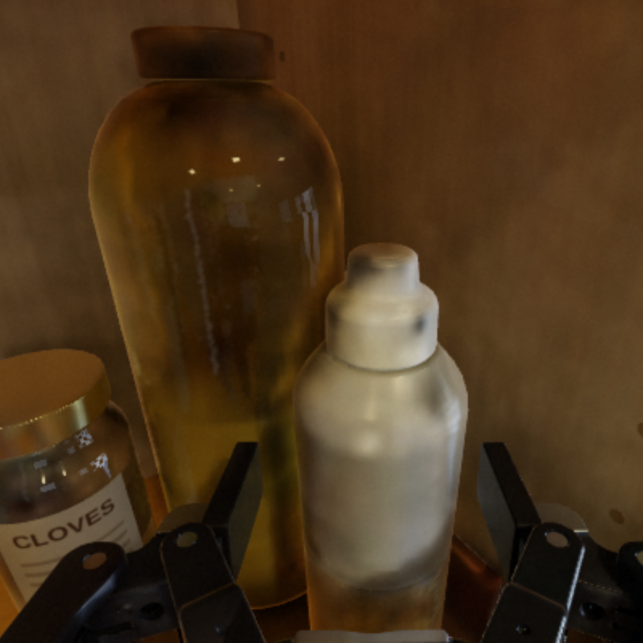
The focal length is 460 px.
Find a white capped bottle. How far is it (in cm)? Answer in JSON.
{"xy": [393, 529], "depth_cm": 14.1}
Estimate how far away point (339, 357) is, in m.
0.133
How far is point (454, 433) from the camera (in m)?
0.136
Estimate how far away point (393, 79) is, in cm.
16.6
